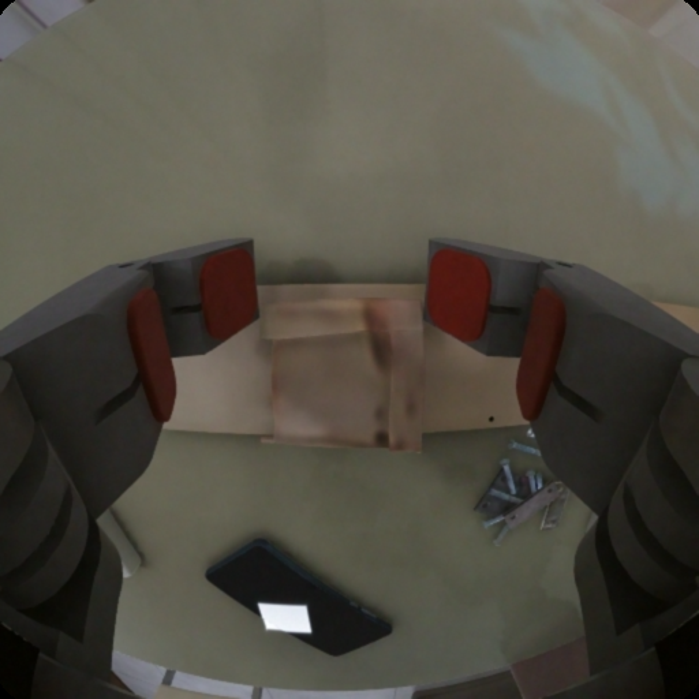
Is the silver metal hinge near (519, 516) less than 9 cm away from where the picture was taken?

nope

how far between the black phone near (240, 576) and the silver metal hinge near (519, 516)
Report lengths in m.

0.214 m

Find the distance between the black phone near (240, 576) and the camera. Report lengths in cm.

20.5 cm

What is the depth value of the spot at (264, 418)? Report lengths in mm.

179 mm

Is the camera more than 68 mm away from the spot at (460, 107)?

yep

